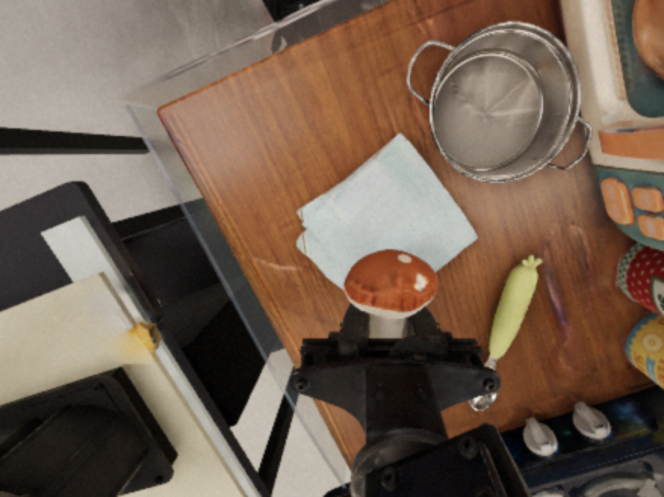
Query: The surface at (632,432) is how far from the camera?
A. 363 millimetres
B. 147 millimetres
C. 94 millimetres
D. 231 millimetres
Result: D. 231 millimetres
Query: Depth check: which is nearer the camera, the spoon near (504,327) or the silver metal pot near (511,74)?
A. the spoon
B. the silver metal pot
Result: B. the silver metal pot
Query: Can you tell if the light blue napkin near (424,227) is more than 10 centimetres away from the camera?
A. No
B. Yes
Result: B. Yes
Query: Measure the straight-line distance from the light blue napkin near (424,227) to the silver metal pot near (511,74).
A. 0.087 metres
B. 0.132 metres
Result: B. 0.132 metres
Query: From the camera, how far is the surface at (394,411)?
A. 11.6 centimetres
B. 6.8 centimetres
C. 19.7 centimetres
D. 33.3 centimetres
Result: A. 11.6 centimetres
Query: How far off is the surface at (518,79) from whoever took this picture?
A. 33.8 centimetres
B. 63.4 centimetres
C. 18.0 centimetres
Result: C. 18.0 centimetres
